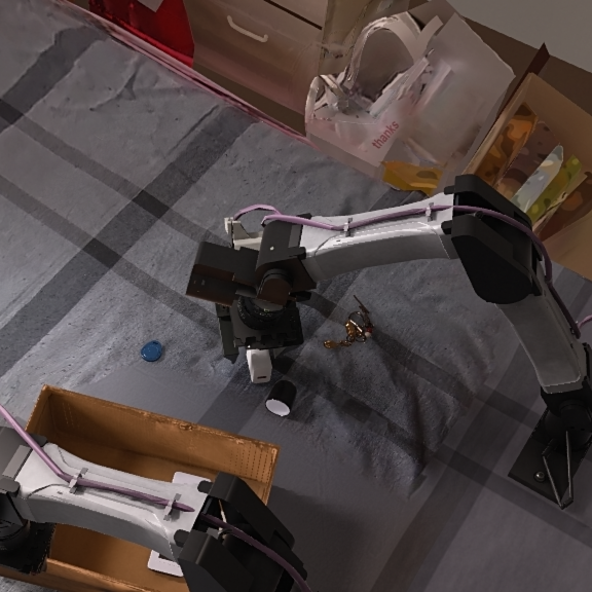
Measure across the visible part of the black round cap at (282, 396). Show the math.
Physical size ≈ 5.0 cm
Endpoints: (274, 414), (290, 381)
Apparent size = √((290 − 274)² + (414 − 381)²) = 37 px
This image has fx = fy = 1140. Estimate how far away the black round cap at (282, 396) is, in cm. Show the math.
Depth = focal length × physical size ÷ apparent size = 1140 × 5.0 ÷ 37 = 154.1 cm
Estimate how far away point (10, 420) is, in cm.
107.2
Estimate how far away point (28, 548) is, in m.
1.21
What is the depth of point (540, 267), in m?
1.30
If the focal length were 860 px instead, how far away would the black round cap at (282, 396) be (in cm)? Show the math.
Depth = focal length × physical size ÷ apparent size = 860 × 5.0 ÷ 37 = 116.2 cm
